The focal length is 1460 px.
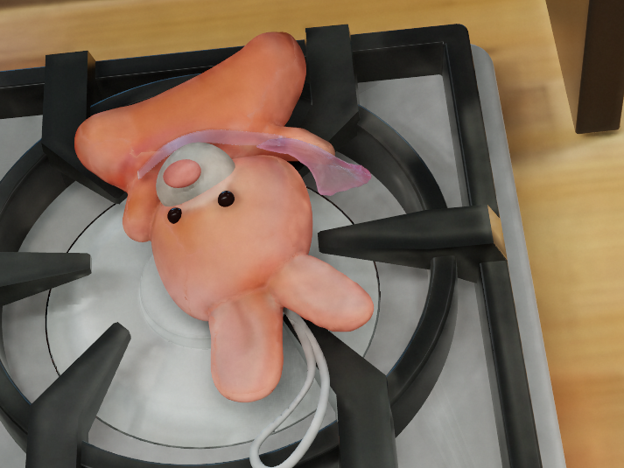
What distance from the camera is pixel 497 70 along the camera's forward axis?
1.307 ft

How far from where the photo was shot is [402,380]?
0.31 m

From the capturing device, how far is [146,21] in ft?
1.38

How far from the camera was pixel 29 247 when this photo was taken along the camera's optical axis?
1.168ft

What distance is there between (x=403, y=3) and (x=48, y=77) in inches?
4.25

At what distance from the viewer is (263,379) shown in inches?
11.82

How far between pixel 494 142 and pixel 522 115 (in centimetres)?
2.8

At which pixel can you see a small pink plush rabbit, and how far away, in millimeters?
(228,144), 331 millimeters

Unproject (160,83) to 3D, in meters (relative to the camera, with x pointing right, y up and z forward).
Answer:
(-0.038, 0.038, 0.365)

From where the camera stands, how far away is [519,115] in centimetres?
38.8

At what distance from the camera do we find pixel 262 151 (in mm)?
335

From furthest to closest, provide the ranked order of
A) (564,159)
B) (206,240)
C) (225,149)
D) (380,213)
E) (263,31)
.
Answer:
(263,31) > (564,159) > (380,213) > (225,149) > (206,240)

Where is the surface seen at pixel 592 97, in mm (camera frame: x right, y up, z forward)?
(71, 34, 371)

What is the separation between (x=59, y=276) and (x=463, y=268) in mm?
91

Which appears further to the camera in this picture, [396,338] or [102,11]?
[102,11]

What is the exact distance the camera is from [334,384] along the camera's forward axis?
0.31m

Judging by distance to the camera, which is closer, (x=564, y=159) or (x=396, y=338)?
(x=396, y=338)
